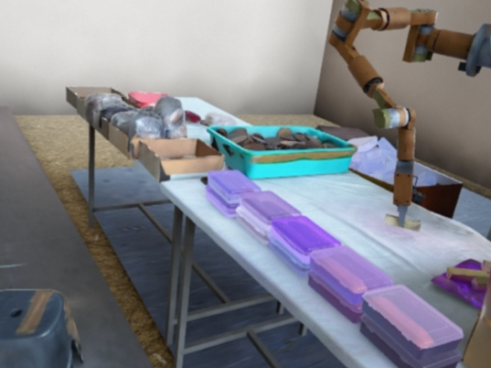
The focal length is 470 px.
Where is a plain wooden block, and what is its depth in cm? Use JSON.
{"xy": [414, 223], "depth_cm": 128.3}
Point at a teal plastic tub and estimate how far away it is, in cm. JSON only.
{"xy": [294, 167], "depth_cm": 162.9}
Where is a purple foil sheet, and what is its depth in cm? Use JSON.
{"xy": [458, 287], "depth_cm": 106.8}
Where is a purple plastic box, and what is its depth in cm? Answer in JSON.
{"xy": [408, 362], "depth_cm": 76.6}
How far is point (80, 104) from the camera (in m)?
2.04
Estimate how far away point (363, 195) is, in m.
1.58
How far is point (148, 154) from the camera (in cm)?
153.0
